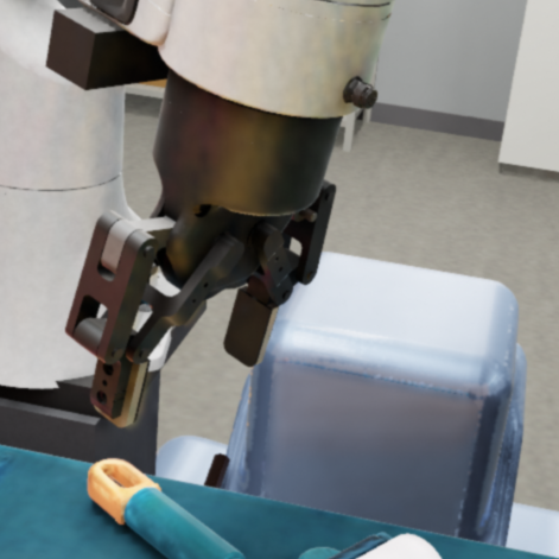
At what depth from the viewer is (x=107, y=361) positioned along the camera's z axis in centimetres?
45.3

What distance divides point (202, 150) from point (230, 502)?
1.022 feet

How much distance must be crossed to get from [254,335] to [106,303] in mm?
126

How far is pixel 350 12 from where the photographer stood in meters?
0.409

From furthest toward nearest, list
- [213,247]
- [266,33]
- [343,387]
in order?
[343,387], [213,247], [266,33]

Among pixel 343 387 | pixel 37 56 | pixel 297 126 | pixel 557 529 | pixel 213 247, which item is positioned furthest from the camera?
pixel 557 529

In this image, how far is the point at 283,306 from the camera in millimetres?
901

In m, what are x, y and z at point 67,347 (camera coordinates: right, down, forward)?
(-0.148, 0.047, 0.765)

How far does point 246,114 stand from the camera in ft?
1.405

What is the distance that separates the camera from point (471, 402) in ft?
2.719

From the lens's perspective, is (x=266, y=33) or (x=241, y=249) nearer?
(x=266, y=33)

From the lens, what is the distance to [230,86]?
0.418m

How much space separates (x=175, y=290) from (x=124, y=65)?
1.502 ft

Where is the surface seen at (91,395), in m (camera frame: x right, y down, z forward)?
(-0.084, 0.052, 0.490)

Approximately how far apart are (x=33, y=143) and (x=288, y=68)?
1.111 feet

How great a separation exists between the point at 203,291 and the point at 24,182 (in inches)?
11.34

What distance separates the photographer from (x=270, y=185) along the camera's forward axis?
17.51 inches

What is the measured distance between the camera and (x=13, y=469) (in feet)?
2.292

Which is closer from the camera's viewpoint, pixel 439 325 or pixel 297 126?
pixel 297 126

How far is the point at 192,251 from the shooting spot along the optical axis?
1.521 feet

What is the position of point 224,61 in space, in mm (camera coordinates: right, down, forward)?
(-20, -82, 415)

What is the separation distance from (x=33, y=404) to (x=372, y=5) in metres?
0.459

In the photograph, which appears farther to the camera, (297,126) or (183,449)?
(183,449)
